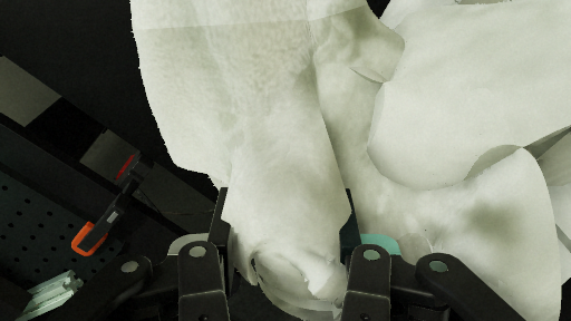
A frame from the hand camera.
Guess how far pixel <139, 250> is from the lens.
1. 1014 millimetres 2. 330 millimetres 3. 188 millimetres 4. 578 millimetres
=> 4
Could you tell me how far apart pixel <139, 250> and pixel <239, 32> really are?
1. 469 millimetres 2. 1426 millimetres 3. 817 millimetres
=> 1
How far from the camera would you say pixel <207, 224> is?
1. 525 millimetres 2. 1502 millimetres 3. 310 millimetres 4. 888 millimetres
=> 2
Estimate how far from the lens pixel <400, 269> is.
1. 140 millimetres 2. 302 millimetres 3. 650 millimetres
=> 1
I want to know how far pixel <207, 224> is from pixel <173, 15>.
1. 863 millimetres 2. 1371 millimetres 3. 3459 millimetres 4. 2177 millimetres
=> 2
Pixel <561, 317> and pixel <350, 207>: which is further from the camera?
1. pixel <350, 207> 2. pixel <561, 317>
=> 2
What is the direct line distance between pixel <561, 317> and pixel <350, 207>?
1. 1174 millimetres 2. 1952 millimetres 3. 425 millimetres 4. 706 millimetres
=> 4
